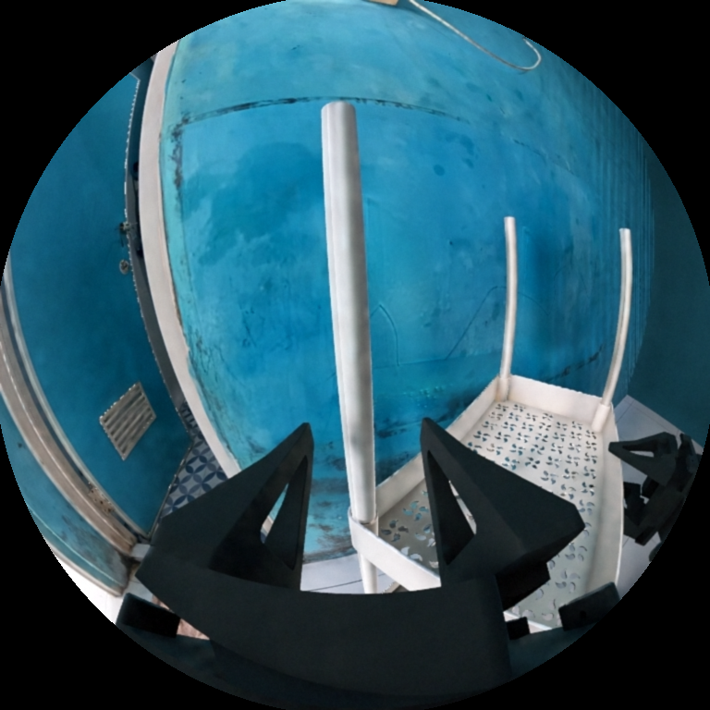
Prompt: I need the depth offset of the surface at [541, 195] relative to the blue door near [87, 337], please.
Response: about -6.2 inches

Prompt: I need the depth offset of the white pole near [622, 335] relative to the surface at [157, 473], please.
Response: about -21.0 inches

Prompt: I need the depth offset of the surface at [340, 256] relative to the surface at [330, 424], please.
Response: about -11.1 inches

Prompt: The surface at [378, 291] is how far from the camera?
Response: about 12.2 inches

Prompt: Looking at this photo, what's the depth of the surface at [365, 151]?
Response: about 9.2 inches

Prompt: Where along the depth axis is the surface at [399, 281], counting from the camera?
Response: about 12.3 inches

